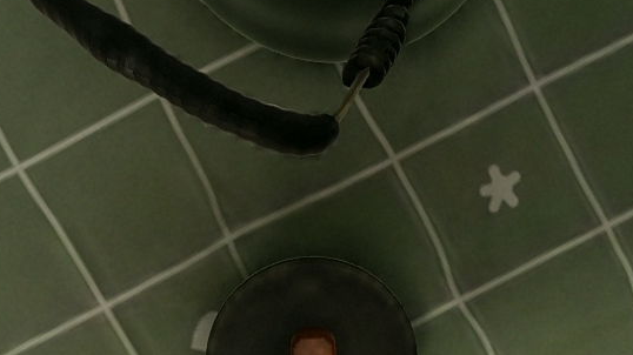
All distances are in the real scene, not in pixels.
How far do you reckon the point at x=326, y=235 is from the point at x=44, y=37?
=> 3.9 inches
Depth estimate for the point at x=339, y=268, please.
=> 7.2 inches
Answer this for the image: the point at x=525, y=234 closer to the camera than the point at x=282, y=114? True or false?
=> false
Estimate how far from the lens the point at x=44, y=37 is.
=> 7.6 inches
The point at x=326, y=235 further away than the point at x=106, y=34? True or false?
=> true
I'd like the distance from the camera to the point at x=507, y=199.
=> 7.8 inches
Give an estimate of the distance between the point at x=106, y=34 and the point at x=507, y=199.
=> 5.1 inches
